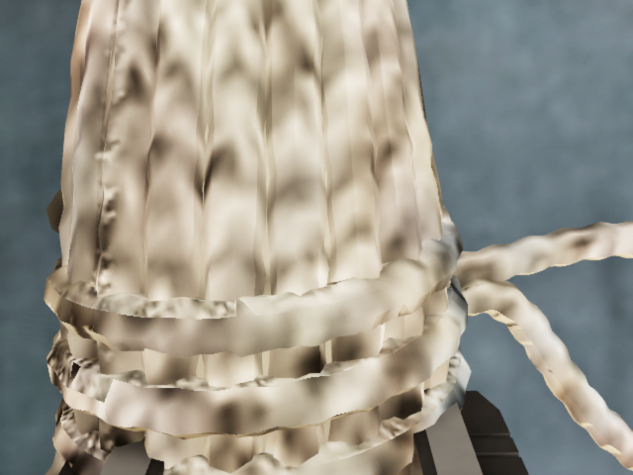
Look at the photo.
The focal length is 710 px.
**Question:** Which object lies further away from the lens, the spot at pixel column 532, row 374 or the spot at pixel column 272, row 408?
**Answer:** the spot at pixel column 532, row 374

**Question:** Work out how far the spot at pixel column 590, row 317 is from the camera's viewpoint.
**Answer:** approx. 17.6 cm

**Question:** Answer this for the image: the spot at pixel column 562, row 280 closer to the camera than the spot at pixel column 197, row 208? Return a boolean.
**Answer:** false

